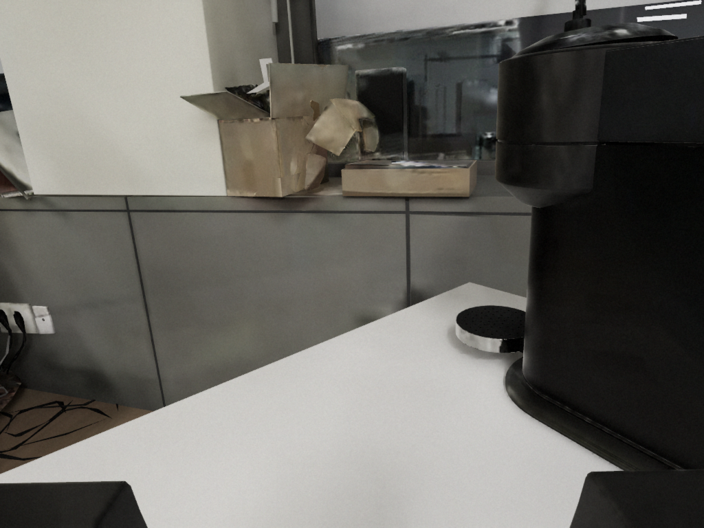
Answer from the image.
how far is the open carton seen at [278, 146] from the flat carton seen at [416, 179] in real life
Answer in feet. Digits only.
=> 1.3
distance camera the flat carton seen at [416, 179]
Answer in feet. Digits only.
=> 3.9
Is the round perforated disc seen at [463, 335] more than 2 feet from where the picture was taken? Return a boolean.
=> False
Which of the surface at [664, 146] and the surface at [202, 67] is the camera farther from?
=> surface at [202, 67]
Camera distance of the open carton seen at [278, 146] in feet? Digits only.
=> 4.2
What is the distance between the round perforated disc seen at [463, 335] and the surface at [221, 262], measured point to point in feet? Digits only.
=> 3.6
depth from camera for the surface at [221, 262]
Answer in feet. Digits only.
=> 4.9
I want to know how far the surface at [469, 316] is from the camera. Answer in feet. Digits only.
=> 1.8
